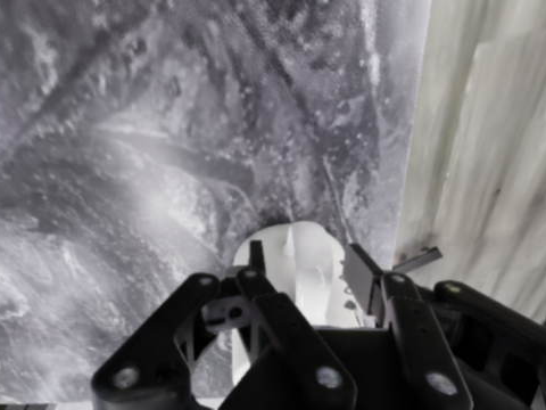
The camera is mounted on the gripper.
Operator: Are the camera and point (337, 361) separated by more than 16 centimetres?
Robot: no
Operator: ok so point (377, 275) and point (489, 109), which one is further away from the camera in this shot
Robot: point (489, 109)
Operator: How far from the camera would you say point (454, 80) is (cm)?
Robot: 114.2
